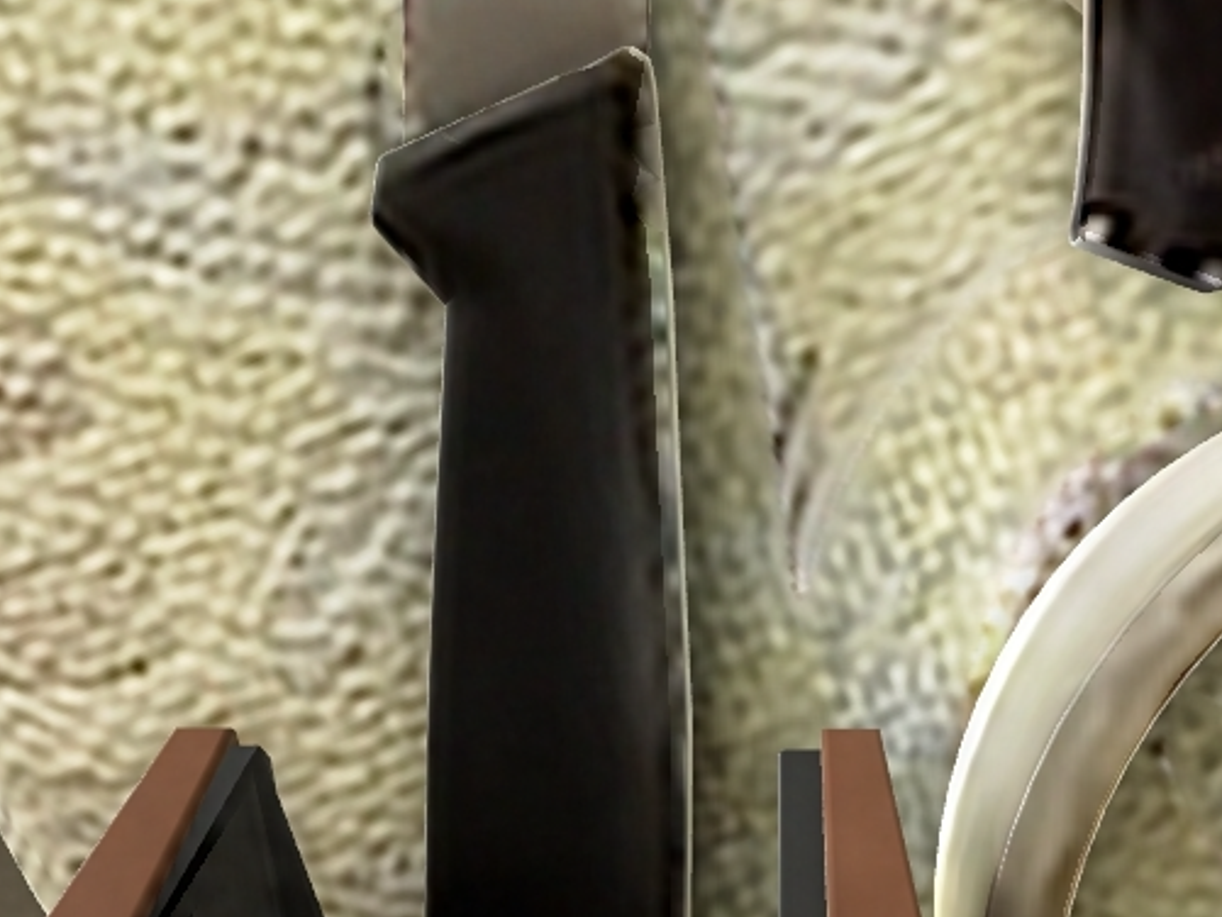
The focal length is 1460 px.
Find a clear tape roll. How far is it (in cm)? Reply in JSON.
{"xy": [1096, 662], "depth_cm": 9.8}
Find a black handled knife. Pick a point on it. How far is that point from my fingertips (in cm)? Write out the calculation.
Where the fingertips would meet: at (543, 872), depth ≈ 11.2 cm
Black handled knife: at (593, 652), depth ≈ 11.5 cm
Ahead = object depth - fingertip depth = 11.5 - 11.2 = 0.3 cm
Right of the fingertips ≈ 0.3 cm
Down from the fingertips ≈ -1.7 cm
Straight-line distance = sqrt(ahead^2 + right^2 + down^2) = sqrt(0.3^2 + 0.3^2 + (-1.7)^2) = 1.8 cm
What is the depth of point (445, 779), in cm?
11.8
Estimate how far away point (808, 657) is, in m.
0.126
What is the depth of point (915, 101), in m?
0.118
